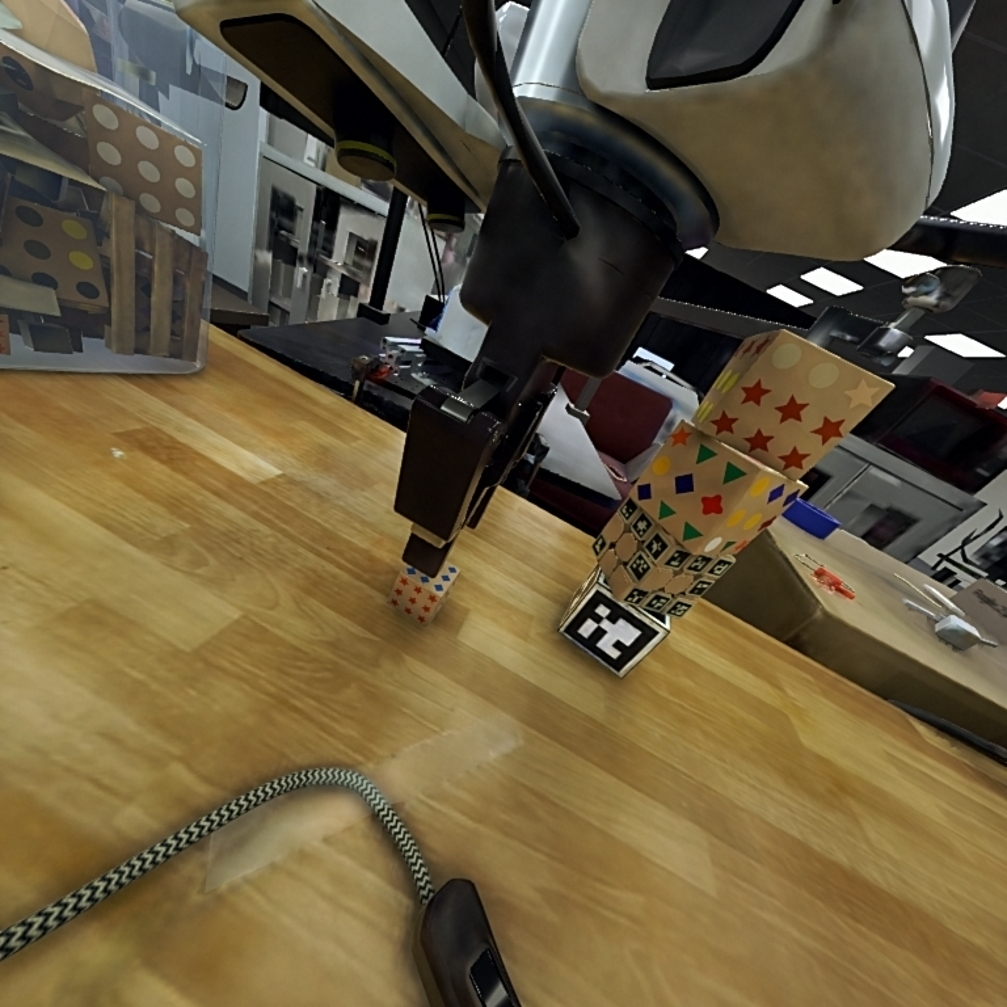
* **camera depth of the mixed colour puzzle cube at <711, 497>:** 18.5 cm
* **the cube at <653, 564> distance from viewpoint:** 20.9 cm
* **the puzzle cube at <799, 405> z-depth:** 16.8 cm
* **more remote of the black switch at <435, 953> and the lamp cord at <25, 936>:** the black switch
